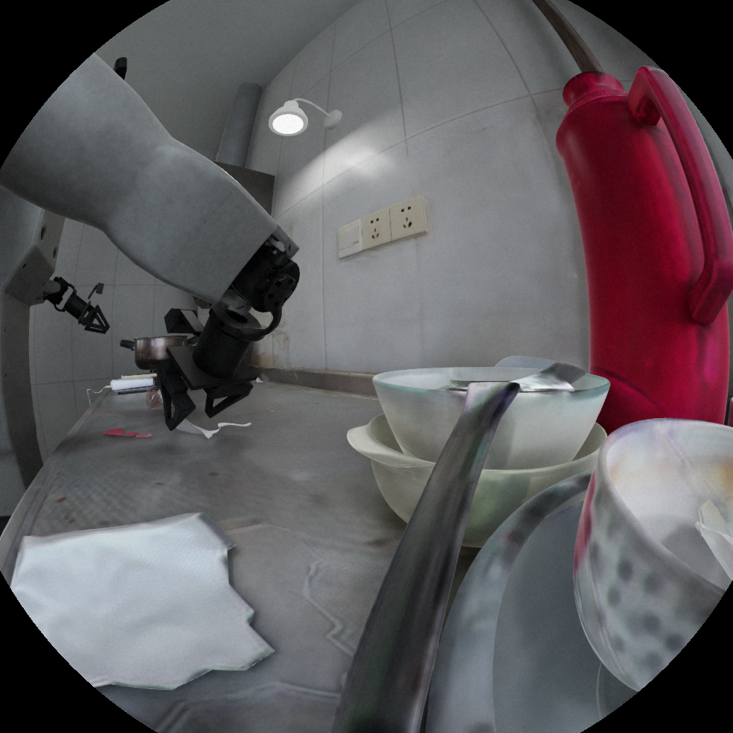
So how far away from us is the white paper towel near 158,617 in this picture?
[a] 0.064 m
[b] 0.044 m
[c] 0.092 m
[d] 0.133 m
[a]
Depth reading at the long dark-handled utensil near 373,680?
0.025 m
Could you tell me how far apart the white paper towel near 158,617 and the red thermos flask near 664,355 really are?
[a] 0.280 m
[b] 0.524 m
[a]
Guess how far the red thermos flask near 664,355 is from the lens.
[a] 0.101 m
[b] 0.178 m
[a]
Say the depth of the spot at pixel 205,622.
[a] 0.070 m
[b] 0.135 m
[a]
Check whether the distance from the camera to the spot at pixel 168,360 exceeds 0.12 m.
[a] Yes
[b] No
[a]
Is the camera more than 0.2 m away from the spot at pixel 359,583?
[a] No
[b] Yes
[a]
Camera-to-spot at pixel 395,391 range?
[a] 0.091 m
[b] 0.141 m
[b]
